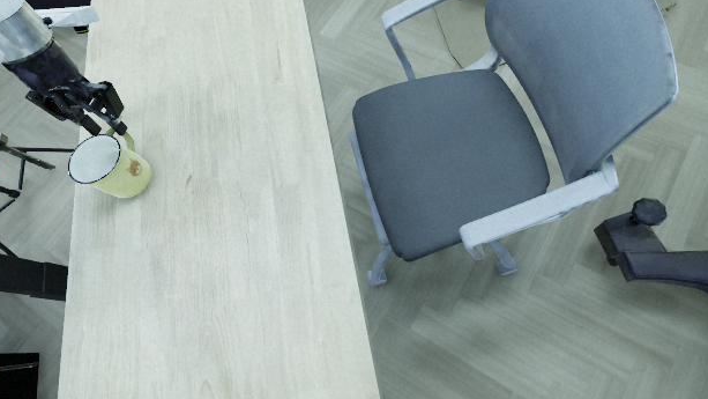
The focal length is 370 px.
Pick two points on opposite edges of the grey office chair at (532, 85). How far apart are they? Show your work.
True size ≈ 66.2 cm
Edges: (366, 197), (657, 3)
Size in pixels = sqrt((657 - 366)^2 + (197 - 3)^2) = 350 px
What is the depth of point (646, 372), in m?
1.12
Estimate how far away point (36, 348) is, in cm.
137.0
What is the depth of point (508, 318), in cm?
122.0
